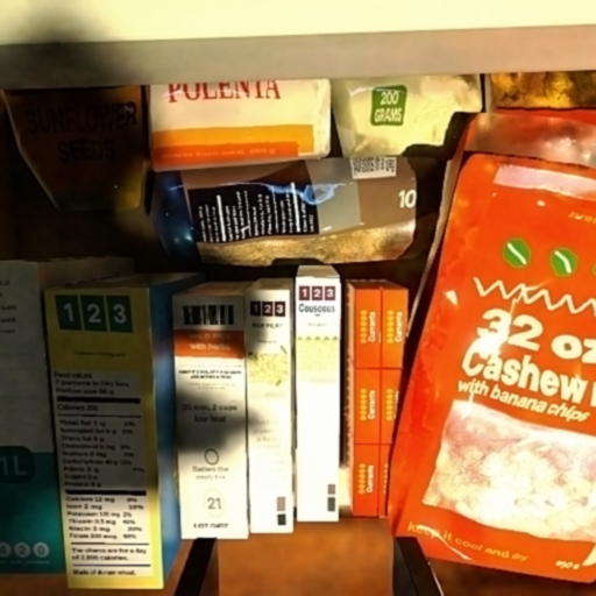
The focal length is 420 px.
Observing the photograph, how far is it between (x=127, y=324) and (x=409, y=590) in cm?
18.0

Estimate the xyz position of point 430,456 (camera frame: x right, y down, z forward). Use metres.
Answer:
(0.089, 0.108, 0.283)

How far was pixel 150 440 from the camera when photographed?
23.4 cm

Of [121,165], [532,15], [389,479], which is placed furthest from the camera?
[121,165]

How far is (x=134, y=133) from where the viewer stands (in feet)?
1.054

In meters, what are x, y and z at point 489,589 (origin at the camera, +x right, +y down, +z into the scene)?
(0.137, 0.209, 0.299)

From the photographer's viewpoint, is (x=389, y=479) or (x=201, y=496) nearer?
(x=201, y=496)

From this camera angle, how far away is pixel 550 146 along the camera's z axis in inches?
9.94

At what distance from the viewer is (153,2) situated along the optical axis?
5.17 inches

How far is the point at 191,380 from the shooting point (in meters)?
0.262

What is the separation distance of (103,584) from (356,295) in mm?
231

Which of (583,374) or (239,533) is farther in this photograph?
(239,533)

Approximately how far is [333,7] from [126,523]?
269mm

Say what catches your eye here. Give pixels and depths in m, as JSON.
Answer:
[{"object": "white rice pilaf box", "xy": [275, 310], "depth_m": 0.257}]

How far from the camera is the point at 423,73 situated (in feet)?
0.543

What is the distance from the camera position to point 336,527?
0.367 metres

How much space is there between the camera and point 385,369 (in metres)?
0.282

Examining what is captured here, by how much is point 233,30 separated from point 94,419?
205 mm
